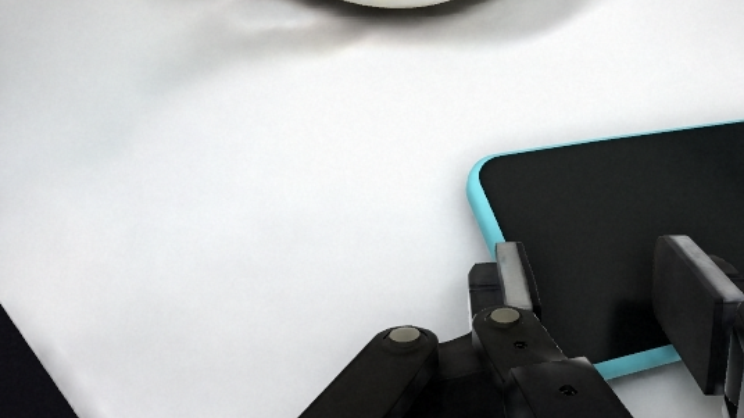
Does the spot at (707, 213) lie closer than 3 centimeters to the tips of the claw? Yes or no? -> No.
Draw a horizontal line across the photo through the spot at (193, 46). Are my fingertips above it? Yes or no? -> No.
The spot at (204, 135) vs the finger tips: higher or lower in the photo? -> In the photo, the spot at (204, 135) appears higher than the finger tips.
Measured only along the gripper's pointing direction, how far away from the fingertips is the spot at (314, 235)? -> Close to 1.7 centimeters.
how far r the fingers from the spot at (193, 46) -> 14.4 centimeters in a straight line.
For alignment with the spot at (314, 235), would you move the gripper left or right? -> That's left.
